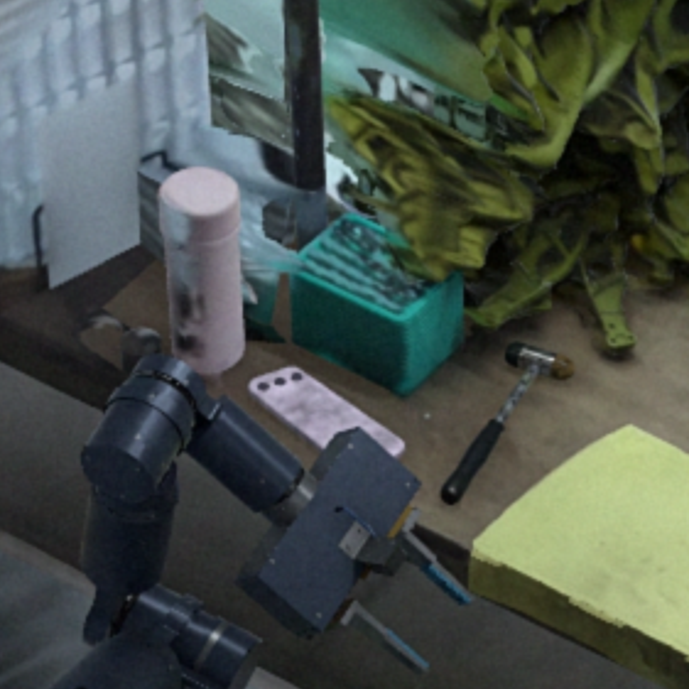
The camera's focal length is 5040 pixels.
### What's the camera depth reading for pixel x=334, y=570? Reply in plain English.
409 cm, roughly.

### In this picture, how far from the camera is pixel x=248, y=589? Reply in plain English.
I'd estimate 408 cm.

### If you measured straight from pixel x=668, y=668 to pixel x=307, y=278 with a ruler, what would you get? Reply in plain English.
It's about 50 cm.

### Is the separation between pixel x=668, y=668 and the camera under 930 cm?
yes

### Tell me the distance from the viewpoint to pixel x=307, y=278. Reply in plain English.
About 452 cm.

### please estimate depth for pixel x=555, y=285
Reply in plain English.
Roughly 461 cm.

### Guess how far pixel x=293, y=288 is from the lens. Reply in plain English.
Depth: 454 cm.

### What is the depth value of pixel x=185, y=638? Reply in plain English.
That's 421 cm.

